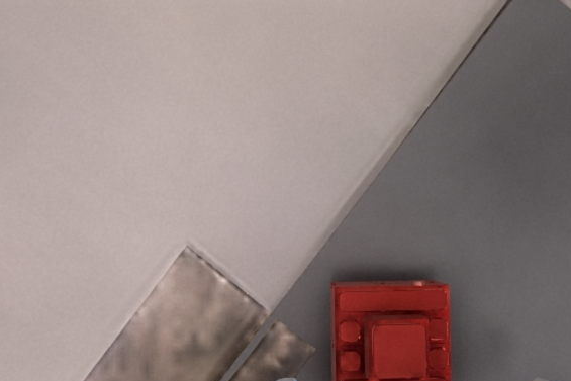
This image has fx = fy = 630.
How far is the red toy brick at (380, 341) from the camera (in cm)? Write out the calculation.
Physical size ~ 3.3 cm
Edge pixels: (331, 343), (449, 340)
Apparent size = sqrt((449 - 331)**2 + (343 - 340)**2) = 118 px
Distance from the camera = focal length * physical size / apparent size = 630 * 3.3 / 118 = 17.6 cm
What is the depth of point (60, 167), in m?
0.194
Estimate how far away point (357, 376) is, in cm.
17.3
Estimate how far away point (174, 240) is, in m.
0.195
